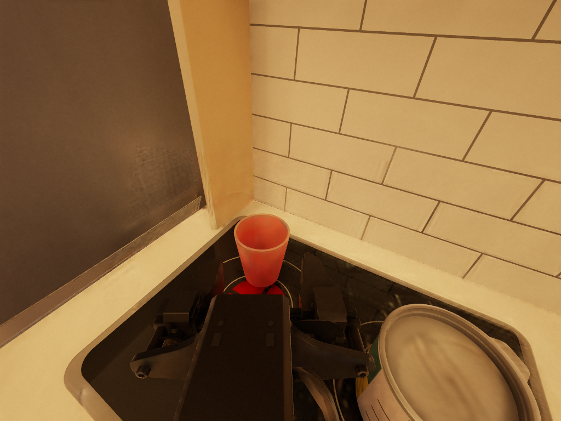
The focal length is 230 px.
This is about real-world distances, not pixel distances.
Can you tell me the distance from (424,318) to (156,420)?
0.164 meters

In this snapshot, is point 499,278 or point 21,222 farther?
point 21,222

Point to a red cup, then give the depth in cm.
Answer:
[258, 262], 17.5 cm

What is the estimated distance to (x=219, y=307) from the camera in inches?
3.09

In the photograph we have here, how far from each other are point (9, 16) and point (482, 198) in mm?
449

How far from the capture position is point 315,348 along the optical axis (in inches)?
3.56

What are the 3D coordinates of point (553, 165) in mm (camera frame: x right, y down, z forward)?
(182, -30, 156)

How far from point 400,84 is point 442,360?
0.587ft

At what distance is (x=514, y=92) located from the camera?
148mm

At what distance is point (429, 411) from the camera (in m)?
0.103

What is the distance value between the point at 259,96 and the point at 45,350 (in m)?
0.263

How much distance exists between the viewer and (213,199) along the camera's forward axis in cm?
24.3

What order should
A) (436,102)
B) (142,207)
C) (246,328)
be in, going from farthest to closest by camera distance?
(142,207) → (436,102) → (246,328)

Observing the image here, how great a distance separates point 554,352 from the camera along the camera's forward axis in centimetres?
17.6

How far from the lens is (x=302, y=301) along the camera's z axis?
11.5cm

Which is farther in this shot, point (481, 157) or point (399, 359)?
point (481, 157)

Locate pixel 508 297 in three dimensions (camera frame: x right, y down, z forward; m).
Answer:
(0.207, 0.079, 0.212)

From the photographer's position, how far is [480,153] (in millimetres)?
172
